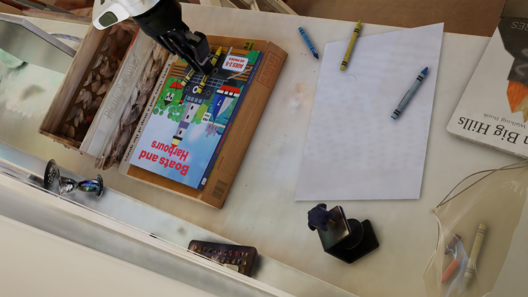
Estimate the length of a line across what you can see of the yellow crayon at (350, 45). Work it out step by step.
Real span ≈ 9.3 cm
Edges: (341, 70), (360, 19)
Span in the image = √((360 - 341)² + (70 - 19)²) = 54 px
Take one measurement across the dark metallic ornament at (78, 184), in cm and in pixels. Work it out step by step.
Real span ≈ 10.9 cm
Edges: (44, 173), (102, 192)
Span in the image = √((102 - 44)² + (192 - 173)²) = 61 px
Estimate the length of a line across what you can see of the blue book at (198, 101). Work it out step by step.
Real span ≈ 25.5 cm
Edges: (165, 177), (224, 45)
Span in the image = √((224 - 165)² + (177 - 45)²) = 145 px
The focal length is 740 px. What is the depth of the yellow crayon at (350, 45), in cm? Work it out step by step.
Distance = focal length × real span / span in the image = 740 × 9.3 / 54 = 127.4 cm
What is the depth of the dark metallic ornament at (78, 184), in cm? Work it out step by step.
Distance = focal length × real span / span in the image = 740 × 10.9 / 61 = 132.2 cm
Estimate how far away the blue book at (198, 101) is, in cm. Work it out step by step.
Distance = focal length × real span / span in the image = 740 × 25.5 / 145 = 130.1 cm
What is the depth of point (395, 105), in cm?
110.8
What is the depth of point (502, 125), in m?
0.97
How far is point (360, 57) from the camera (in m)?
1.19
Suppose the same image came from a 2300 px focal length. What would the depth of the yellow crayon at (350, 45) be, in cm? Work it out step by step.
Distance = focal length × real span / span in the image = 2300 × 9.3 / 54 = 396.1 cm
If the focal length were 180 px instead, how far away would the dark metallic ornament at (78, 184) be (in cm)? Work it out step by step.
Distance = focal length × real span / span in the image = 180 × 10.9 / 61 = 32.2 cm
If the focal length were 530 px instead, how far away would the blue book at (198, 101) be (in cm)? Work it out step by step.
Distance = focal length × real span / span in the image = 530 × 25.5 / 145 = 93.2 cm
